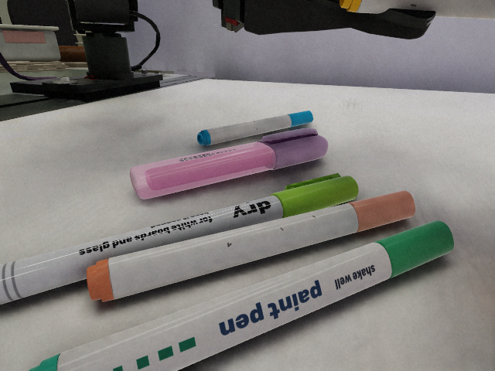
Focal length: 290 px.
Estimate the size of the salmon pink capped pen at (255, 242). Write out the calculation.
True size ≈ 9.2 cm
Endpoints: (87, 284), (357, 217)
Size in pixels = √((357 - 87)² + (284 - 217)²) = 278 px
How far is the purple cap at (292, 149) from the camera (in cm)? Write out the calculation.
True size ≈ 2.2 cm
Endpoints: (288, 130), (296, 164)
Size in pixels = √((296 - 288)² + (164 - 130)²) = 35 px
Depth = focal length × true size / size in pixels = 290 × 2.2 / 35 = 18.2 cm
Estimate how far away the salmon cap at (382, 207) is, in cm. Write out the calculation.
True size ≈ 1.2 cm
Endpoints: (379, 195), (386, 224)
Size in pixels = √((386 - 379)² + (224 - 195)²) = 30 px
Depth = focal length × true size / size in pixels = 290 × 1.2 / 30 = 11.6 cm
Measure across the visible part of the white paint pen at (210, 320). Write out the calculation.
True size ≈ 1.1 cm
Endpoints: (204, 302), (222, 350)
Size in pixels = √((222 - 204)² + (350 - 302)²) = 51 px
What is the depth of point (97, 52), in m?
0.42
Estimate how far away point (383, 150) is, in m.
0.22
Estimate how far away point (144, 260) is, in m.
0.09
